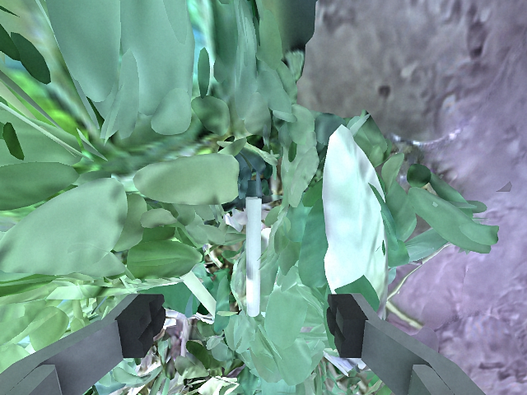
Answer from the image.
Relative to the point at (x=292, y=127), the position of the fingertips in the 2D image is lower.
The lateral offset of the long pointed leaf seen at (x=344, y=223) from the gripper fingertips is 79 mm right.
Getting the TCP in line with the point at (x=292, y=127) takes 33 mm right and 97 mm up.
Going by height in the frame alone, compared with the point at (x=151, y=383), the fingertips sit higher.
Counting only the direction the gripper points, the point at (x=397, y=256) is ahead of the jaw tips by 95 mm.
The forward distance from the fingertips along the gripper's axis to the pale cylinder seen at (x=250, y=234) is 88 mm.
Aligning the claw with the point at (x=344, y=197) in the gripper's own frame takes 76 mm right and 40 mm up.
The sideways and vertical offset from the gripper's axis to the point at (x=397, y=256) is 145 mm right and 25 mm down.
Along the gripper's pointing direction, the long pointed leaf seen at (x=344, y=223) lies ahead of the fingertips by 76 mm.
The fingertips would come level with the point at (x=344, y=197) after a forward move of 71 mm.
